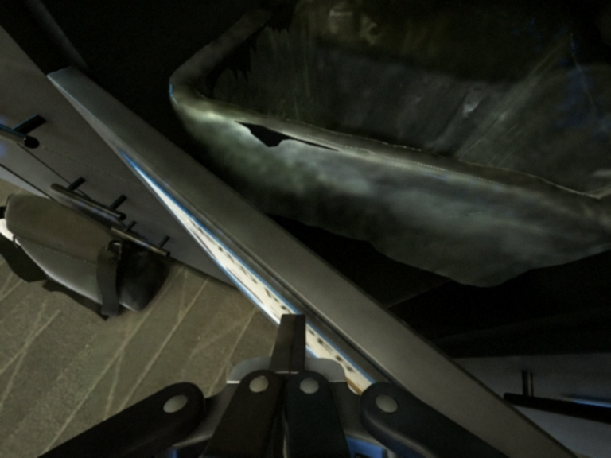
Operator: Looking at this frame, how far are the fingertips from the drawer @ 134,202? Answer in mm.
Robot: 403
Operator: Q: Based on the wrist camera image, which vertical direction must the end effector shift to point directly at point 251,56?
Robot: up
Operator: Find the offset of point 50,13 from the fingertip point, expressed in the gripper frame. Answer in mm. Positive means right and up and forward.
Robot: [-168, 188, 73]
